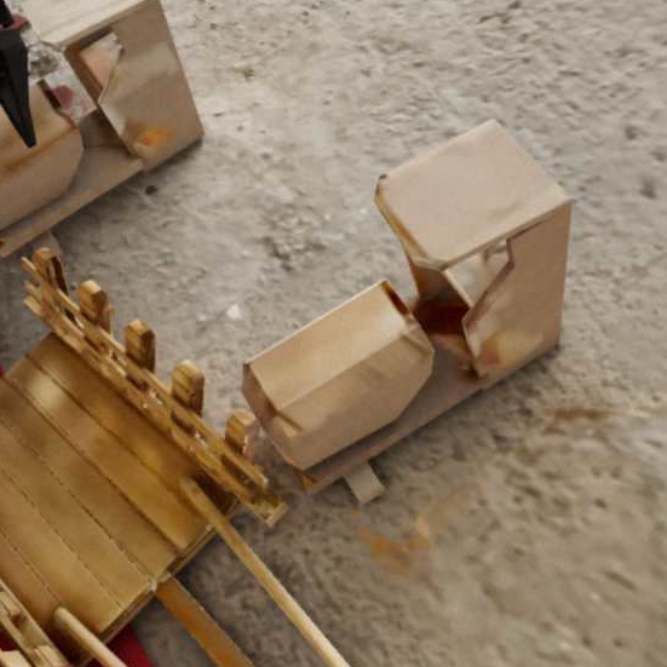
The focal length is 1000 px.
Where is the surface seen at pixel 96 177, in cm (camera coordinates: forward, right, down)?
(102.4, -24.3, -16.0)

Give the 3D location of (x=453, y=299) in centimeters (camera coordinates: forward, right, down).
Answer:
(84.7, 10.2, -2.9)

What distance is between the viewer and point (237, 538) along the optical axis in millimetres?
770

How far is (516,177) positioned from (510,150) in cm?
2.6

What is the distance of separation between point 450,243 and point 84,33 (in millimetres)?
432

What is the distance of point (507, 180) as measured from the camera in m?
0.699

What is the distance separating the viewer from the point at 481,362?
786 millimetres

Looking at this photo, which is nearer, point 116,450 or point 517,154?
point 517,154

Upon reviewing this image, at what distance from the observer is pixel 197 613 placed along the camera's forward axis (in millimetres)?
771

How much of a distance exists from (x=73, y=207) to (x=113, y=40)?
173mm

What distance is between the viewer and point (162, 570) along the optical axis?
2.590 ft

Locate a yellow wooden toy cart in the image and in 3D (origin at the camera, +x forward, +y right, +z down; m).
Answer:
(49,518), at (0.830, -0.235, 0.153)

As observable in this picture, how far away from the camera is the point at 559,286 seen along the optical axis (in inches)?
29.94

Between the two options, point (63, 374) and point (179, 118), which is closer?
point (63, 374)

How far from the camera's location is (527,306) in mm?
759

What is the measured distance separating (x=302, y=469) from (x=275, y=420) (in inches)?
2.46

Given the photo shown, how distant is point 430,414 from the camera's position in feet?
2.638
